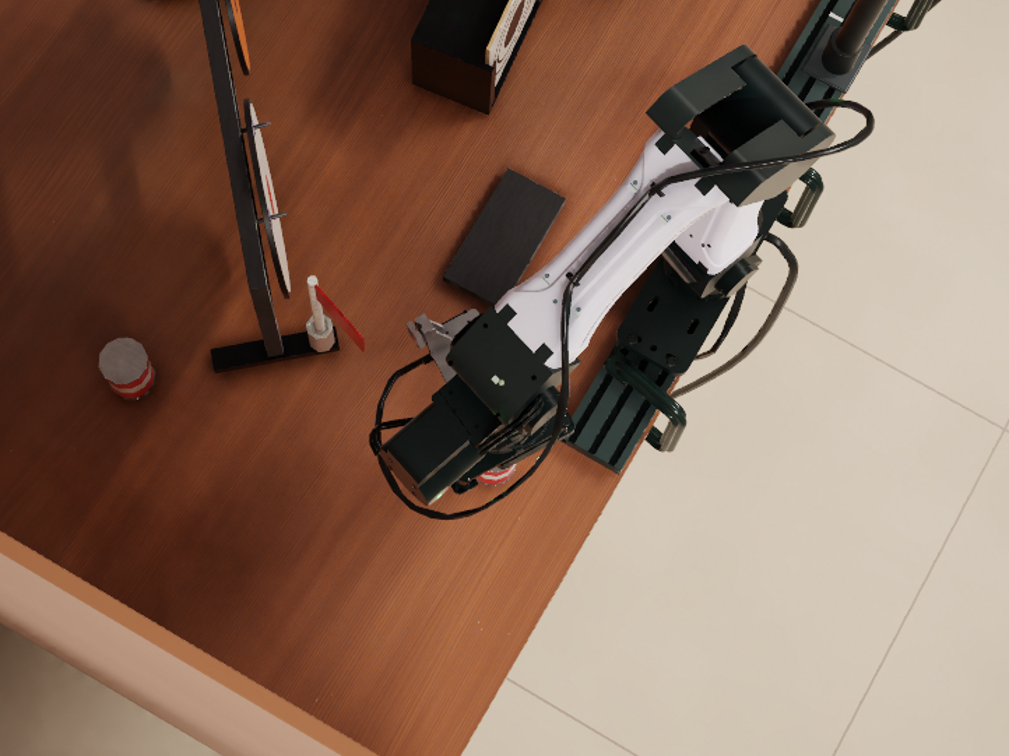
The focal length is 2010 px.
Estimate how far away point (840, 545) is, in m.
2.53
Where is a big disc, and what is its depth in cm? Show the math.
Pixel: (271, 227)
Edge pixels: (247, 98), (287, 298)
Apparent span = √((287 - 247)² + (298 - 98)²) = 204 px
True span ≈ 16.8 cm
Distance = focal length · true span / apparent span = 2010 · 16.8 / 204 = 165.5 cm
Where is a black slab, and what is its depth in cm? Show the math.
Pixel: (487, 277)
Edge pixels: (471, 295), (537, 183)
Apparent span = √((537 - 471)² + (295 - 183)²) = 130 px
True span ≈ 12.3 cm
Distance = focal length · true span / apparent span = 2010 · 12.3 / 130 = 190.2 cm
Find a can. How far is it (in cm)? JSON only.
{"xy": [137, 383], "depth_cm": 172.9}
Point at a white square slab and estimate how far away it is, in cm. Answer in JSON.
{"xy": [496, 51], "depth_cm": 177.3}
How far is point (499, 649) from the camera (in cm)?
170.5
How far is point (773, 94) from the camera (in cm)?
138.8
